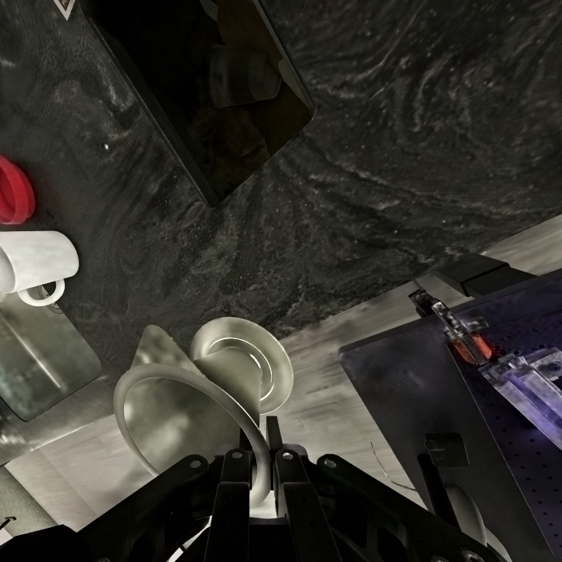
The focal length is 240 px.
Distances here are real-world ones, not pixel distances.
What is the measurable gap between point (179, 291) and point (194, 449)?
0.217 metres

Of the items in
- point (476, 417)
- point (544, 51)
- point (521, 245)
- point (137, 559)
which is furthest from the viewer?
point (521, 245)

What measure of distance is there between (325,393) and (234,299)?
47.34 inches

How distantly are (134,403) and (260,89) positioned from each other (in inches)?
20.02

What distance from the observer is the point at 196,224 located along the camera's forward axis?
11.42 inches

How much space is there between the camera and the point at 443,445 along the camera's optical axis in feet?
1.269

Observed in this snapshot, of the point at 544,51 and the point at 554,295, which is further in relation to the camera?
the point at 554,295

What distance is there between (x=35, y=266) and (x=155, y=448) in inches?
12.46

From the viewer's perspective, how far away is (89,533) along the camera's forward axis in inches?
2.08

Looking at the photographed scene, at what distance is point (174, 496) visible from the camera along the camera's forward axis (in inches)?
2.89

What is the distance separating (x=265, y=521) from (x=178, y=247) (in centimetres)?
29.6

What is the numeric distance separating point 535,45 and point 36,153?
20.69 inches

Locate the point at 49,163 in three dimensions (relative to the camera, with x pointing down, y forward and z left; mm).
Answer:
(-159, 312, 333)

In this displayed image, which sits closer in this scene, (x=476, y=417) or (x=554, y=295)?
(x=554, y=295)

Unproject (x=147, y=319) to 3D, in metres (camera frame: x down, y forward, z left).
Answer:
(0.068, 0.341, 0.221)

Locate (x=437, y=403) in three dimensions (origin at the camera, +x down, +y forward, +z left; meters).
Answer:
(0.216, 0.413, -0.252)

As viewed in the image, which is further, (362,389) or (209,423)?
(362,389)

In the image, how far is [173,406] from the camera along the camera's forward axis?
6.01 inches

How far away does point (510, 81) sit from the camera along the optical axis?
22.1 centimetres

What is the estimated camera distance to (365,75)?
234 millimetres

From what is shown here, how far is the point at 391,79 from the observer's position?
232 millimetres

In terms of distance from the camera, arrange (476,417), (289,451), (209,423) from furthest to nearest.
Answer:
(476,417) > (209,423) > (289,451)

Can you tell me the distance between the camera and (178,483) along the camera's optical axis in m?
0.076
